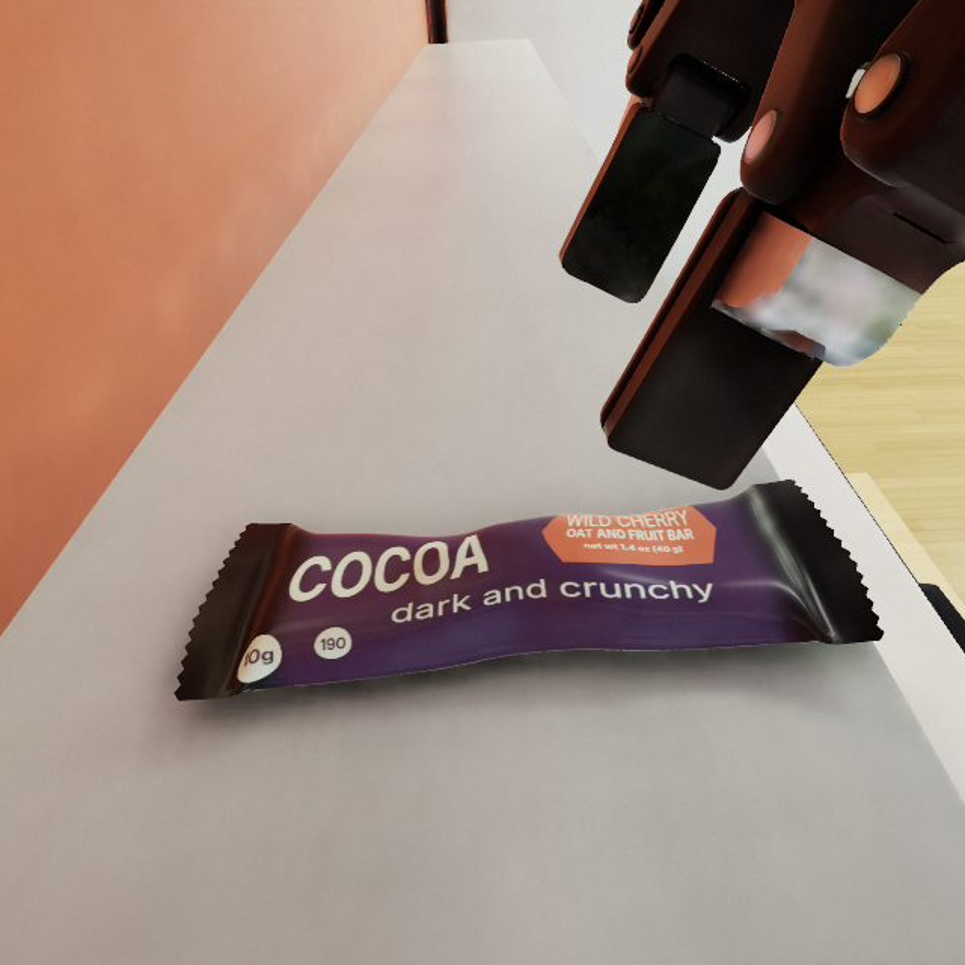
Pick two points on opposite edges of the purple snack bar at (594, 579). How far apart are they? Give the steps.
Real size ≈ 14.4 cm
Endpoints: (197, 614), (850, 557)
Size in the image = sqrt((850 - 197)^2 + (614 - 557)^2) = 655 px
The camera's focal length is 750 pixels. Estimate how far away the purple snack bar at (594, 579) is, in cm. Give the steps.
Depth = focal length * real size / size in the image = 750 * 14.4 / 655 = 16.5 cm
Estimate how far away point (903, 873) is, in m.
0.121
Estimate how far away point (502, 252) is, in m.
0.386
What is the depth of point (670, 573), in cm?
15.9
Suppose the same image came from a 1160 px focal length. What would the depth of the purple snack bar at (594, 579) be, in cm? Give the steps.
Depth = focal length * real size / size in the image = 1160 * 14.4 / 655 = 25.5 cm
